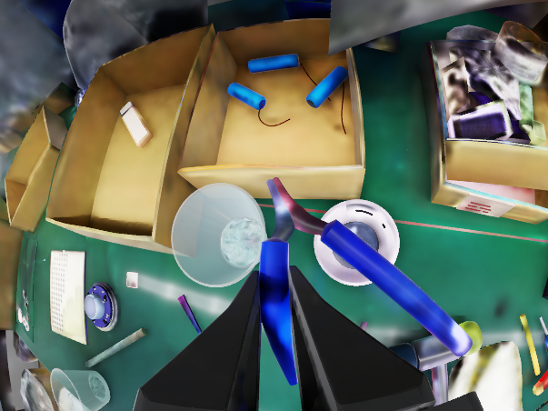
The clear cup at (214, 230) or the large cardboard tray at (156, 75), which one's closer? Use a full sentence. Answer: Depth-wise, of the large cardboard tray at (156, 75) and the clear cup at (214, 230), the nearer is the clear cup.
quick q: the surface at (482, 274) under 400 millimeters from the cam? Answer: yes
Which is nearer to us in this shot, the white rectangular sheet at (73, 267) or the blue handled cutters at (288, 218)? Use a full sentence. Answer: Between the white rectangular sheet at (73, 267) and the blue handled cutters at (288, 218), the lens is nearest to the blue handled cutters.
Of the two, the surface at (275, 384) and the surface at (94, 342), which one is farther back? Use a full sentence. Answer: Given the surface at (275, 384) and the surface at (94, 342), the farther one from the lens is the surface at (94, 342).
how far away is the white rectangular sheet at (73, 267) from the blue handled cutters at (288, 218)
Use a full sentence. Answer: distance from the blue handled cutters at (288, 218) to the white rectangular sheet at (73, 267) is roughly 348 millimeters
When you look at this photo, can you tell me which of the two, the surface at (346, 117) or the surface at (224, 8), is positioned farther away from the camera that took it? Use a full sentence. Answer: Checking the surface at (346, 117) against the surface at (224, 8), the farther from the camera turns out to be the surface at (224, 8).
